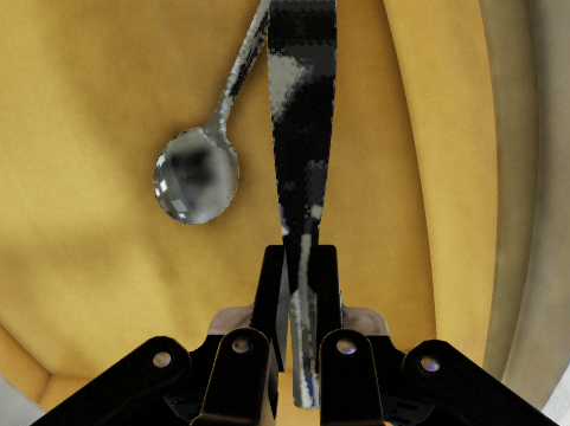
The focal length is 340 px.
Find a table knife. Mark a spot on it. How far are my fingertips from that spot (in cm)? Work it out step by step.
Where the fingertips would meet: pixel (303, 266), depth ≈ 11.4 cm
Table knife: pixel (296, 13), depth ≈ 7.2 cm
Forward = object depth - fingertip depth = 7.2 - 11.4 = -4.2 cm
Right of the fingertips ≈ 0.0 cm
Down from the fingertips ≈ -6.8 cm
Distance = √(forward² + right² + down²) = √((-4.2)² + 0.0² + (-6.8)²) = 8.0 cm
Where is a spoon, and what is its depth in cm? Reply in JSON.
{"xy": [205, 157], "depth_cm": 15.9}
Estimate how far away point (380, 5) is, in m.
0.126
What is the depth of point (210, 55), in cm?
13.6
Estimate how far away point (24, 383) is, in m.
0.259
